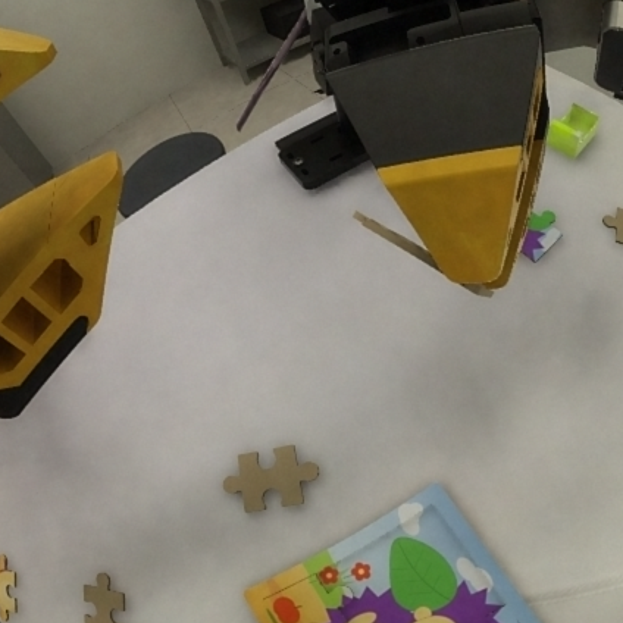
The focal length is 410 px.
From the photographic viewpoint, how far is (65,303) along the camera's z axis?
8.6 cm

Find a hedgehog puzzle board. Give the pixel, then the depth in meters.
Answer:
(409, 585), 0.213 meters

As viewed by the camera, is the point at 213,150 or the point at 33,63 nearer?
the point at 33,63

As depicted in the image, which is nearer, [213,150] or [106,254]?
[106,254]

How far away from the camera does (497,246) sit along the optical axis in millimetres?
97

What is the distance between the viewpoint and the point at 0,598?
0.819 feet

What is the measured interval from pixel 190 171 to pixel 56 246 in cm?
94.7

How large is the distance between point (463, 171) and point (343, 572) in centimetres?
24.4

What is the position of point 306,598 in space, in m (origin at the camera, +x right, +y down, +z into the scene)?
(-0.004, 0.184, 0.220)

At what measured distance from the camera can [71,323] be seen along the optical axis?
8.8 cm

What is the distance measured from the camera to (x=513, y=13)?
3.10 inches

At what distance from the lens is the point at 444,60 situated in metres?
0.085

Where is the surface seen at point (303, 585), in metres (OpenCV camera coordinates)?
(-0.006, 0.176, 0.225)

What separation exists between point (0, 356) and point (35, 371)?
1.0 cm

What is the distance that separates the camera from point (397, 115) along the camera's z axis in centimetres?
9.3

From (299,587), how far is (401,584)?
6.5cm

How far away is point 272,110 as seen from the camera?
5.875 ft

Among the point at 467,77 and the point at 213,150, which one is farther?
the point at 213,150
